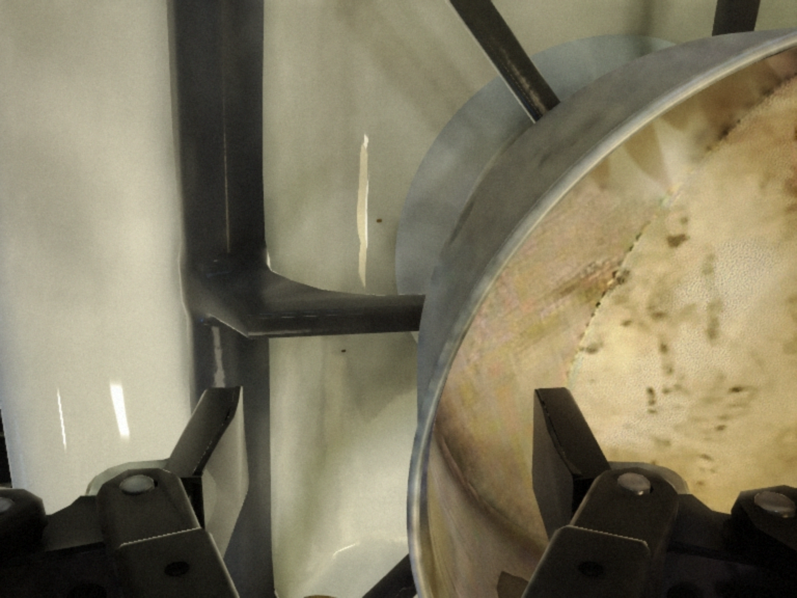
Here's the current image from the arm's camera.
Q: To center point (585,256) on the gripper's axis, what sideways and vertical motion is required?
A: right: 4.4 cm / up: 2.5 cm
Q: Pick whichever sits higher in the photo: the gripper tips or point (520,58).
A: point (520,58)
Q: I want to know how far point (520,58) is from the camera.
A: 18.9 cm
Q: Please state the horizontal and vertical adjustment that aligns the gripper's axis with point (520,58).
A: right: 2.6 cm / up: 6.9 cm
